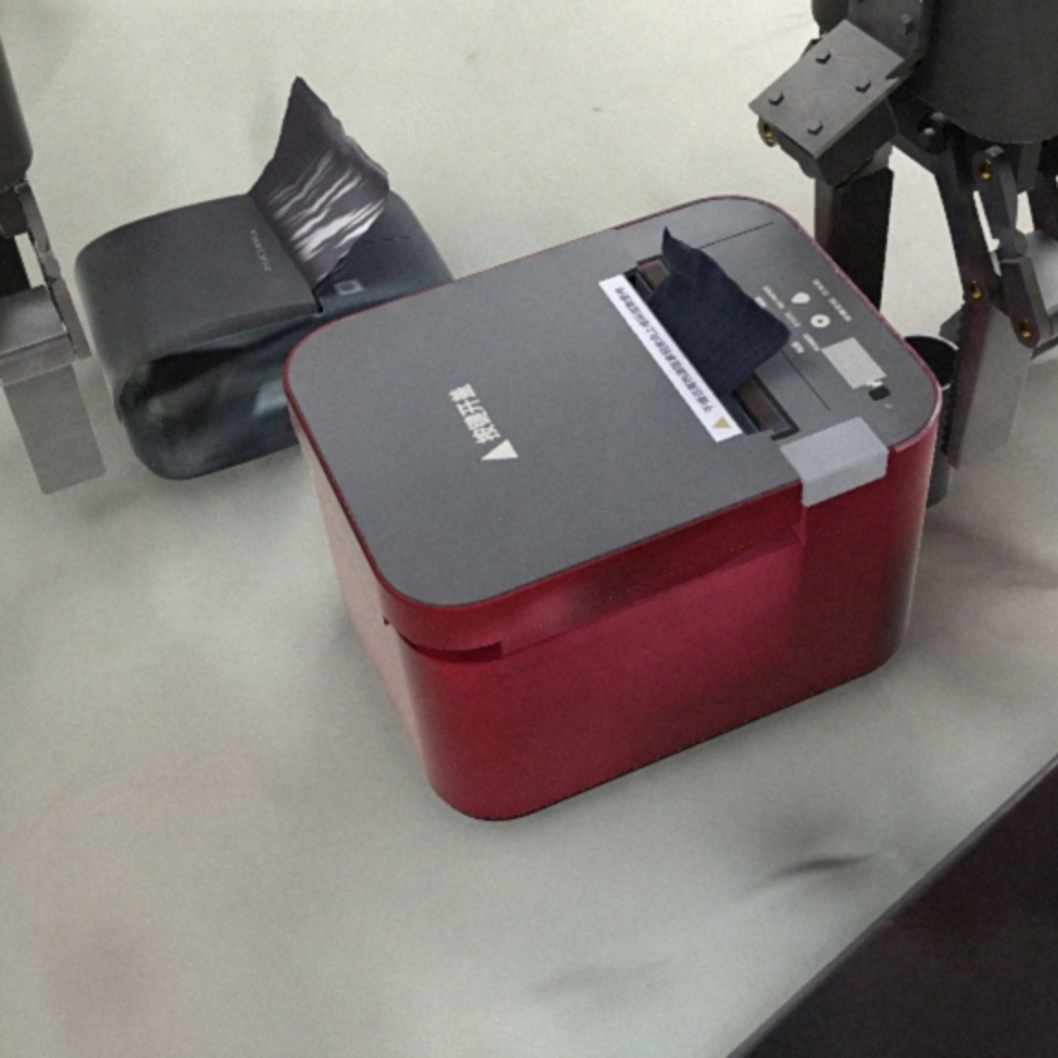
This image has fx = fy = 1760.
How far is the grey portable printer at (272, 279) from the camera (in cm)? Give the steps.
Physical size ≈ 11.8 cm
Edge pixels: (114, 407), (389, 186)
Size in pixels = √((389 − 114)² + (407 − 186)²) = 353 px
Distance = focal length × physical size / size in pixels = 1760 × 11.8 / 353 = 58.8 cm
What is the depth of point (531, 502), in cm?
45.5
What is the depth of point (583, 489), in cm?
45.7
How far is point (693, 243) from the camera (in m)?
0.52
